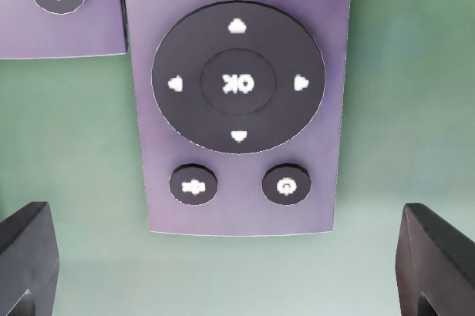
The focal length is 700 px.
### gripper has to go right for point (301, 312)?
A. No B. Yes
B

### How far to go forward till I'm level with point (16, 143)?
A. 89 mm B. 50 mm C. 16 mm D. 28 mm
B

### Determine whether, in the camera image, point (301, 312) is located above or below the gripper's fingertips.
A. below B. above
A

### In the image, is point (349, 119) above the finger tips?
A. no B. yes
B

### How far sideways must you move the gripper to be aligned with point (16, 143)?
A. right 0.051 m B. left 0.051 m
B

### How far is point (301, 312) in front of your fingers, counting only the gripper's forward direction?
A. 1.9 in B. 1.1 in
A

